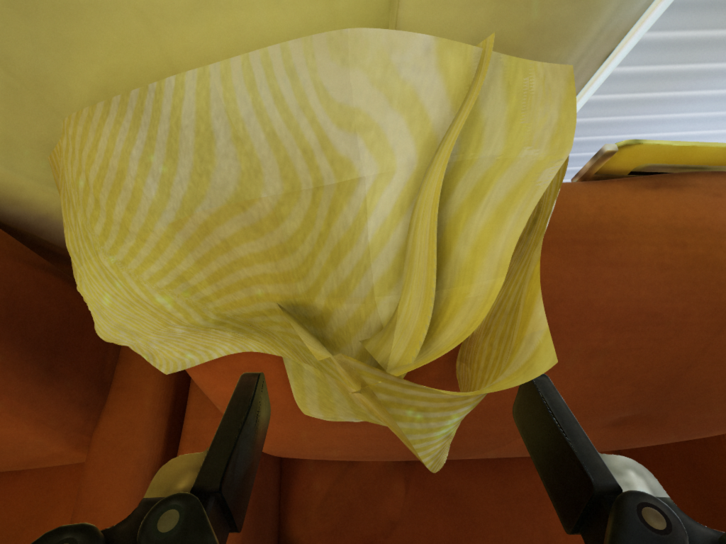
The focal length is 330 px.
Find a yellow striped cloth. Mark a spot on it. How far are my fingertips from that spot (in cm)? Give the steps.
Where the fingertips would meet: pixel (389, 363), depth ≈ 12.5 cm
Yellow striped cloth: pixel (293, 207), depth ≈ 13.3 cm
Forward = object depth − fingertip depth = 13.3 − 12.5 = 0.8 cm
Right of the fingertips ≈ -3.8 cm
Down from the fingertips ≈ -6.0 cm
Total distance = √(forward² + right² + down²) = √(0.8² + (-3.8)² + (-6.0)²) = 7.1 cm
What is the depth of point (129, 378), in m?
0.40
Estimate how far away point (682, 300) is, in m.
0.21
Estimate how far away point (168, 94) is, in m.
0.13
